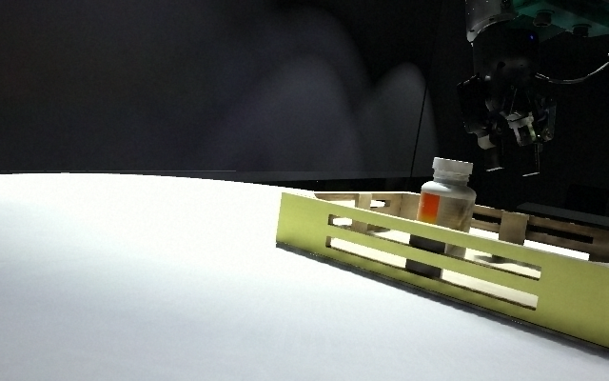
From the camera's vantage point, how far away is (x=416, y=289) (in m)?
0.362

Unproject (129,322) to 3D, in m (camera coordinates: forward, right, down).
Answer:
(0.232, -0.088, 0.067)

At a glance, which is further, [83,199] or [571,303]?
[83,199]

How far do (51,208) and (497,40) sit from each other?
20.74 inches

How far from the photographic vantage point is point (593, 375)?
0.246m

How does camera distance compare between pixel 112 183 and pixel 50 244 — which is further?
pixel 112 183

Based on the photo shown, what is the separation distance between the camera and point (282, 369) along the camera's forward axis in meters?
0.207

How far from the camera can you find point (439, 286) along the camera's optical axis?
349 millimetres

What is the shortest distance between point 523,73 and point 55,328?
0.553 metres

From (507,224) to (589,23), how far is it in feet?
0.794

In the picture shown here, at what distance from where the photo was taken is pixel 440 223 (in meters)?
0.464

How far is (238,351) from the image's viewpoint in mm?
217

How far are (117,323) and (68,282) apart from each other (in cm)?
6.7

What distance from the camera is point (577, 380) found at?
0.237 m

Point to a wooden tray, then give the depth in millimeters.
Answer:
[510,267], 480 millimeters

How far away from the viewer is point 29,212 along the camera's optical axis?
0.436 metres

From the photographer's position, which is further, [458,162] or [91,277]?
[458,162]

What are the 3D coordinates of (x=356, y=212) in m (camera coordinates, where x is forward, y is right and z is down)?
(0.395, 0.045, 0.019)

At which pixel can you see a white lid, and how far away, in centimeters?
[464, 167], 46.5 centimeters
